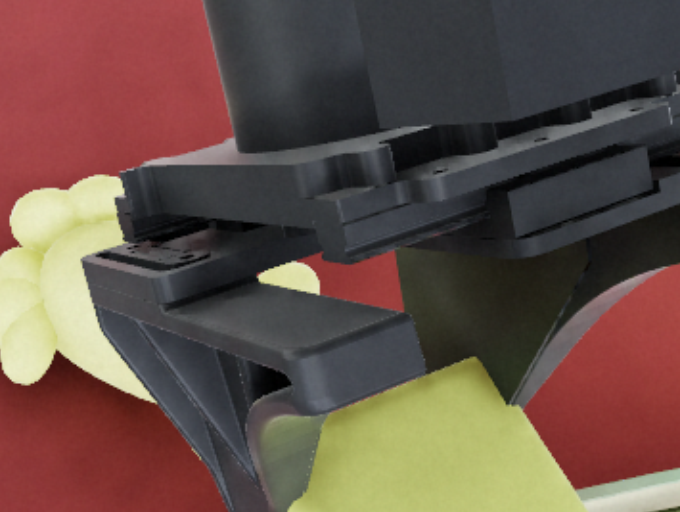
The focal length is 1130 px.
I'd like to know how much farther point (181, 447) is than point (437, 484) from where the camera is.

17.3 cm

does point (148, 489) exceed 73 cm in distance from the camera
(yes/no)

no

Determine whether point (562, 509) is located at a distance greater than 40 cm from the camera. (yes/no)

no

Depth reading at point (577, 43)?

11.9 cm

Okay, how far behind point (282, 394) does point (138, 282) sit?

4.2 cm

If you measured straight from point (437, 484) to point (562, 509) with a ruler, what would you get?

2.8 cm

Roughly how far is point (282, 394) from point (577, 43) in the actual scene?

7.3 cm

